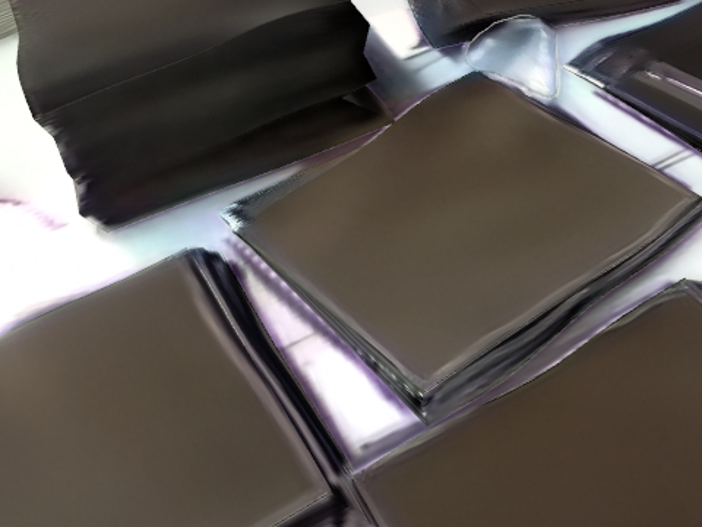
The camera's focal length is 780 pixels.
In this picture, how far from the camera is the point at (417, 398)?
392 mm
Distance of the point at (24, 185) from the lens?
618 mm
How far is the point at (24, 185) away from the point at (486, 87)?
361 mm
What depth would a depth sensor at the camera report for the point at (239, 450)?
385 mm
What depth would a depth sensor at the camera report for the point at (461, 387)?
394 mm
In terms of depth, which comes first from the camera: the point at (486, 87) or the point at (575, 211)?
the point at (575, 211)
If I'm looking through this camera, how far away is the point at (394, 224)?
483 mm
